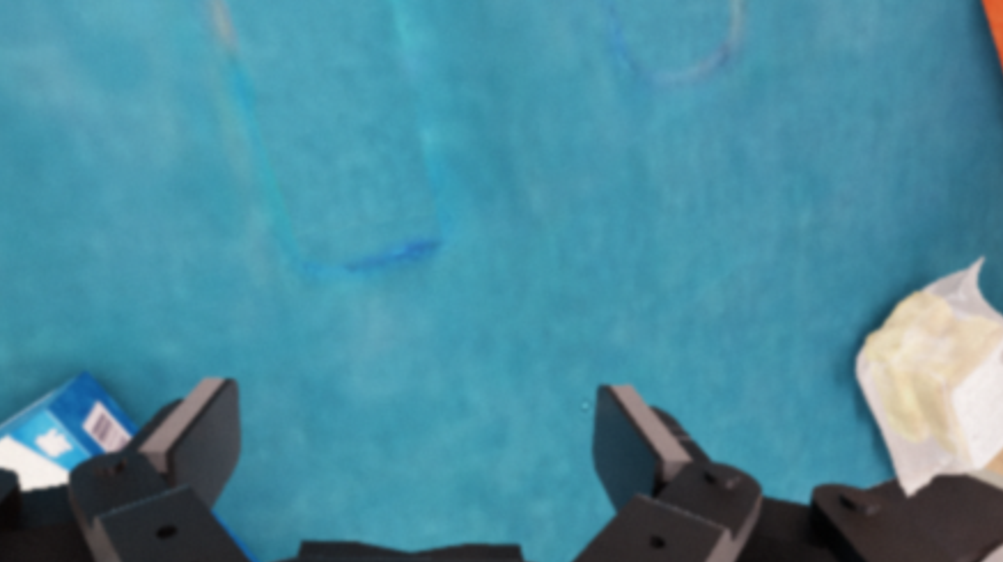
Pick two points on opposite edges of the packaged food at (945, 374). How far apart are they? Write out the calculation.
Real span ≈ 11.4 cm
Opposite edges: (911, 293), (983, 465)
Apparent span = √((983 − 911)² + (465 − 293)²) = 186 px
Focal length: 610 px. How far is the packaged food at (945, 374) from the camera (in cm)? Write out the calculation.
Depth = focal length × real span / apparent span = 610 × 11.4 / 186 = 37.4 cm
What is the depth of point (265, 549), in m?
0.304
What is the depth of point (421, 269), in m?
0.305
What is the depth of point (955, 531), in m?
0.514
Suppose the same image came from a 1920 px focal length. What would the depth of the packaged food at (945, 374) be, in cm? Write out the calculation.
Depth = focal length × real span / apparent span = 1920 × 11.4 / 186 = 117.7 cm
